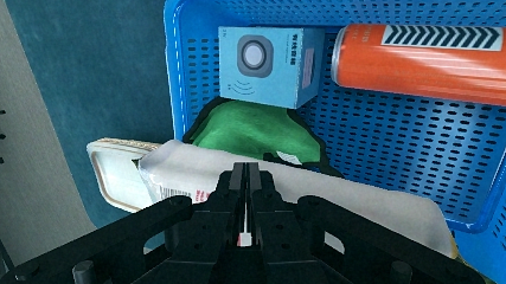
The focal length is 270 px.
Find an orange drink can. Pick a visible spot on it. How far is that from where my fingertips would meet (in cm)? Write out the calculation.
Where the fingertips would meet: at (246, 183), depth ≈ 15.2 cm
Orange drink can: at (376, 63), depth ≈ 22.6 cm
Forward = object depth - fingertip depth = 22.6 - 15.2 = 7.4 cm
Right of the fingertips ≈ 10.6 cm
Down from the fingertips ≈ -8.8 cm
Straight-line distance = √(forward² + right² + down²) = √(7.4² + 10.6² + (-8.8)²) = 15.6 cm
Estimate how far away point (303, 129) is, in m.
0.283
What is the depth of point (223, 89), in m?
0.290
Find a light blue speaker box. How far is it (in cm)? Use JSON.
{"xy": [273, 59], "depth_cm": 25.2}
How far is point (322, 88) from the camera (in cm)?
31.0
